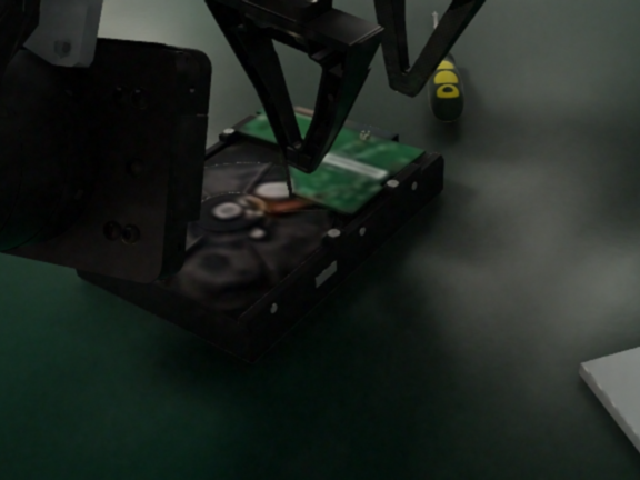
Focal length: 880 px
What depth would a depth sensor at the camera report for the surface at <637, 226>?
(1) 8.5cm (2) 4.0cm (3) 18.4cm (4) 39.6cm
4

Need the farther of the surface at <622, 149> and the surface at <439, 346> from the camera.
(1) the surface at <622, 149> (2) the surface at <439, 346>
1

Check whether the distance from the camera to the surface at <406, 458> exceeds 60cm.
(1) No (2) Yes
1

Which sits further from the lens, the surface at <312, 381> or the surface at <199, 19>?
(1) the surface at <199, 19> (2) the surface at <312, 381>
1

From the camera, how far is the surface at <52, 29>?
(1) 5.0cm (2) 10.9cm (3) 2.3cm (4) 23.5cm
4

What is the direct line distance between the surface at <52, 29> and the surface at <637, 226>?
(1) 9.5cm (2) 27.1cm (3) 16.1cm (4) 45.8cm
2

